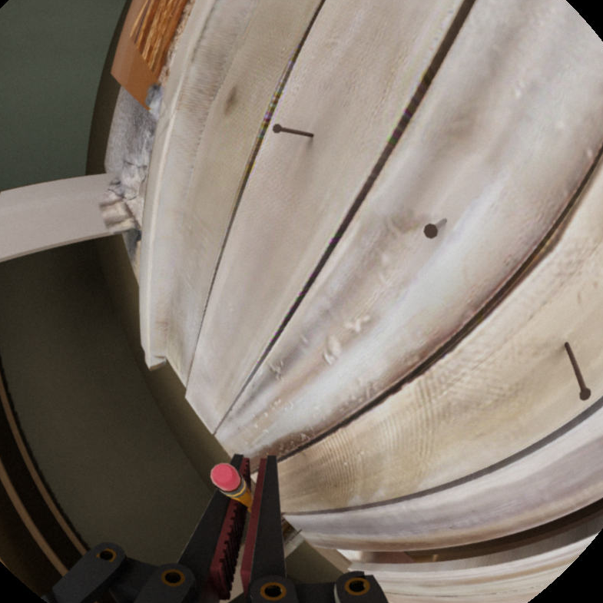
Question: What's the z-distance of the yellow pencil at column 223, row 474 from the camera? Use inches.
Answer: 2.3

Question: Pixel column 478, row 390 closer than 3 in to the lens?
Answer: No

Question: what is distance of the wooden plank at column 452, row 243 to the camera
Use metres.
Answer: 0.093

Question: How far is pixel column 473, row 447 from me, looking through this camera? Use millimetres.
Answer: 104

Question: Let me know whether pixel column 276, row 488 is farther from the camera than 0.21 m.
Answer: No

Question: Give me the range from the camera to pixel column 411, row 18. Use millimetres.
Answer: 63

